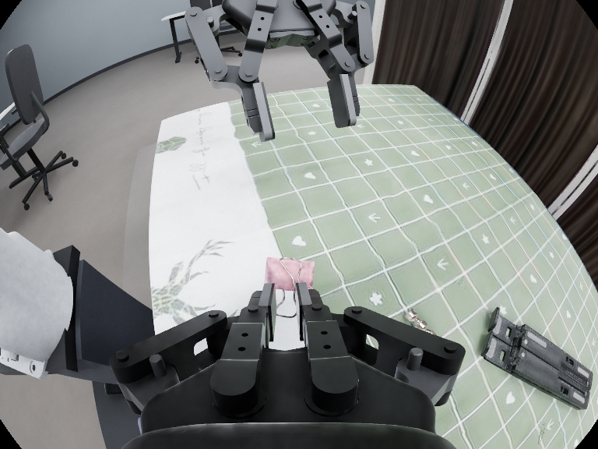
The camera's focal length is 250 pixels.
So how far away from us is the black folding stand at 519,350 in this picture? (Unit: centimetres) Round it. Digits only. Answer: 17
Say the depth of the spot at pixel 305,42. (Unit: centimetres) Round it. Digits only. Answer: 14
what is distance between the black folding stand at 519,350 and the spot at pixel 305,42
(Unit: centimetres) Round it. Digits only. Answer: 37
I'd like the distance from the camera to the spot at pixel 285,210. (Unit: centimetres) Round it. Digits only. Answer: 30
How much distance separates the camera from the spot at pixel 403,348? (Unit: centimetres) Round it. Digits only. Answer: 8
